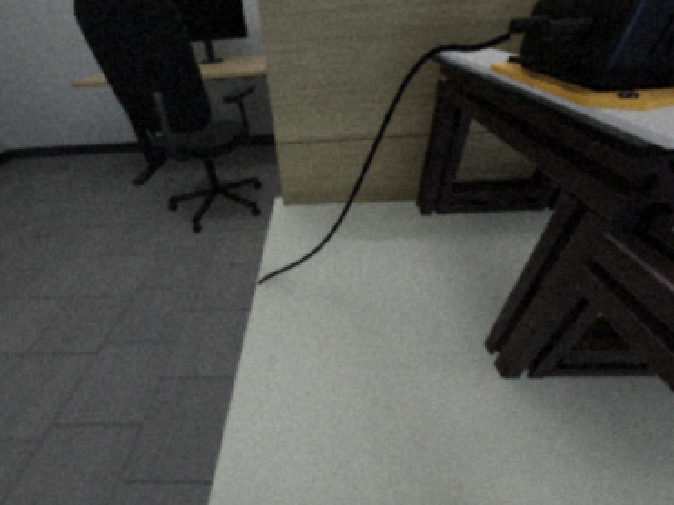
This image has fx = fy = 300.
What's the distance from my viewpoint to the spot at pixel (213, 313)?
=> Around 1.257 m
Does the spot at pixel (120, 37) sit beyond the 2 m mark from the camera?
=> Nope
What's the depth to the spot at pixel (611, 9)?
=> Around 0.171 m
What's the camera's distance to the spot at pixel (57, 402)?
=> Around 0.947 m
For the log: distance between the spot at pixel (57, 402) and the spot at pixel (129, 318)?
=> Around 0.365 m
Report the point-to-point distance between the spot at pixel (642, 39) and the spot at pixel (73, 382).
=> Around 1.515 m
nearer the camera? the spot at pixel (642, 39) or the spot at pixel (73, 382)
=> The spot at pixel (642, 39)
